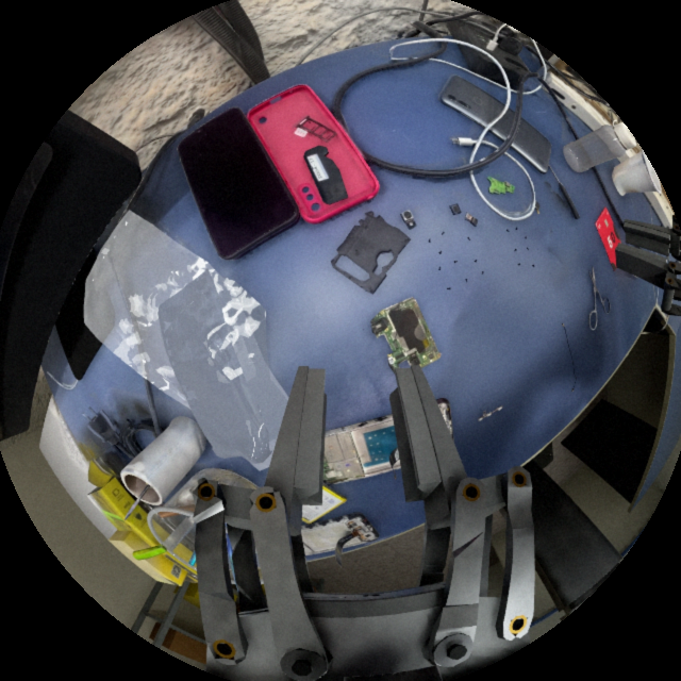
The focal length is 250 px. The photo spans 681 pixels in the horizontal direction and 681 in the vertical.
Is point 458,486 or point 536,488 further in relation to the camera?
point 536,488

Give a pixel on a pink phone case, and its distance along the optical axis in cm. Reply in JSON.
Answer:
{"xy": [350, 167], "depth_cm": 18.7}

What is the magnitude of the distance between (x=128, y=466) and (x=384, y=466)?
0.852 feet

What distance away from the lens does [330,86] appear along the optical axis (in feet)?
0.549

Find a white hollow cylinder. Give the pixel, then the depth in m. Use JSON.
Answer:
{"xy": [184, 438], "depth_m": 0.206}

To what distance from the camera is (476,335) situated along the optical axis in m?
0.217

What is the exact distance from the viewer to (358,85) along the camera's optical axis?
16.7 cm

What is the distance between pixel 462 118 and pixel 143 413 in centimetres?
53.0

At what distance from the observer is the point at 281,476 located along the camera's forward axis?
2.68 inches

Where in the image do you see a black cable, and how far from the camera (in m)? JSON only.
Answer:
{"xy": [514, 126], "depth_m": 0.130}

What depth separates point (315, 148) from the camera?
17.9cm

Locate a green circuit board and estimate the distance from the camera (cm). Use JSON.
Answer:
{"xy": [401, 328], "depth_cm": 21.3}

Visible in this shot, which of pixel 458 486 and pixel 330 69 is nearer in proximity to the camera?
pixel 458 486

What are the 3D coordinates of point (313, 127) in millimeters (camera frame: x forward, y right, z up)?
(178, -27, 210)

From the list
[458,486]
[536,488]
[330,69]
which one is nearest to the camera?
[458,486]

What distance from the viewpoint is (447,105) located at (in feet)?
0.546

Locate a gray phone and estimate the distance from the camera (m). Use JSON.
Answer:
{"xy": [459, 98], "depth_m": 0.158}

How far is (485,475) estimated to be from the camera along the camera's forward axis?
25.1cm

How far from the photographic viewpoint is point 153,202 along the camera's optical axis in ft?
0.635

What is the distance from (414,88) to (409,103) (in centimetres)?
3.2

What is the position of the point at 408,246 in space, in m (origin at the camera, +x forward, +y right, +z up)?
(0.203, 0.060, 0.084)

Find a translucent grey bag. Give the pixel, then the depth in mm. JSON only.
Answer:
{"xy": [201, 381], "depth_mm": 186}

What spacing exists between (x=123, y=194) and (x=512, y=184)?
361mm
